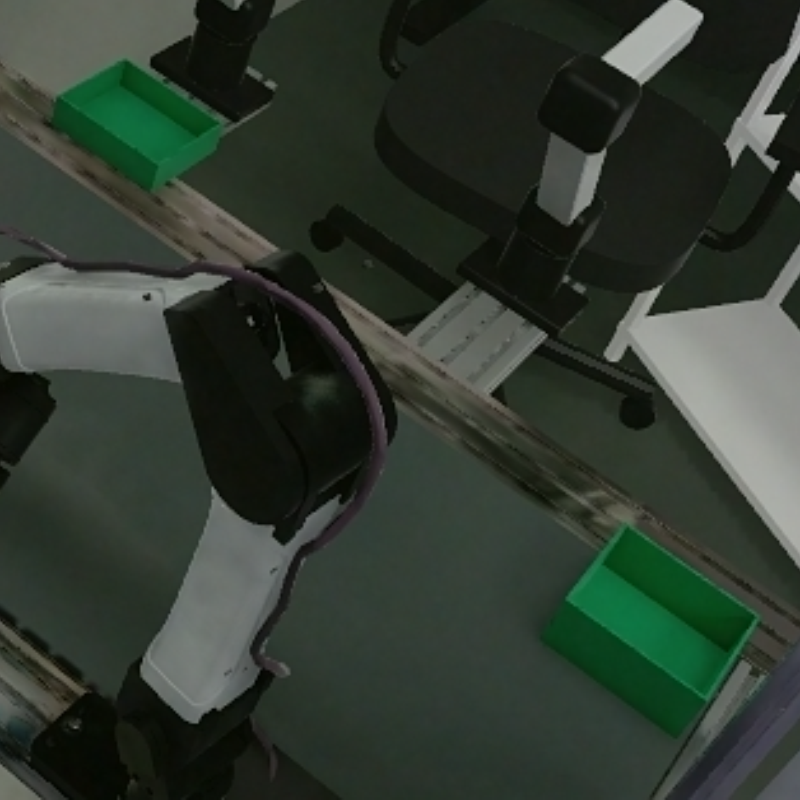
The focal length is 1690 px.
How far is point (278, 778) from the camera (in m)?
1.212
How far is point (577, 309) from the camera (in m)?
1.673
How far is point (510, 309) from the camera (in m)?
1.668
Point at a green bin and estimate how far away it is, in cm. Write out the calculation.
Pixel: (673, 638)
Endpoints: (582, 578), (720, 680)
Size in the image = √((720 − 582)² + (680 − 578)²) = 172 px
Physical size ≈ 14.4 cm
Distance = focal length × physical size / size in the image = 1690 × 14.4 / 172 = 141.5 cm
